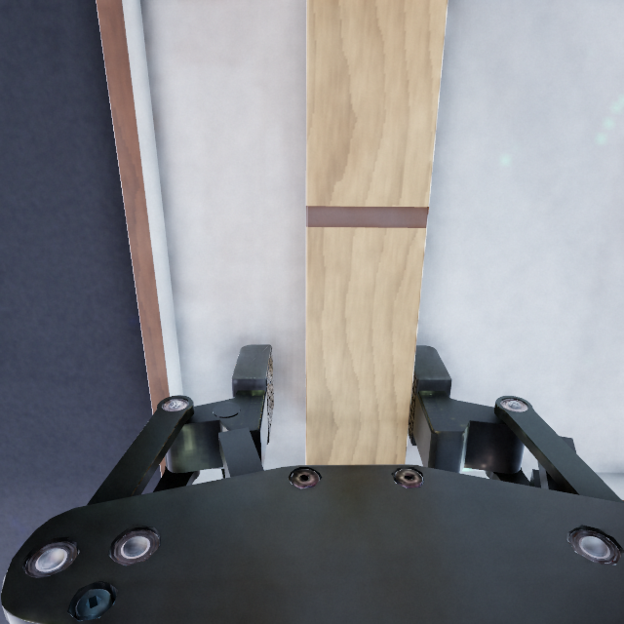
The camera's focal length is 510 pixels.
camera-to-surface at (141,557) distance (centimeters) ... 6.6
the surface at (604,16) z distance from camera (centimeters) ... 10.9
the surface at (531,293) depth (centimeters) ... 13.3
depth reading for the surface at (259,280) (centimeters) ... 13.2
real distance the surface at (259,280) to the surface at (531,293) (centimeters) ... 7.0
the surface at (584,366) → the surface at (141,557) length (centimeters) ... 12.3
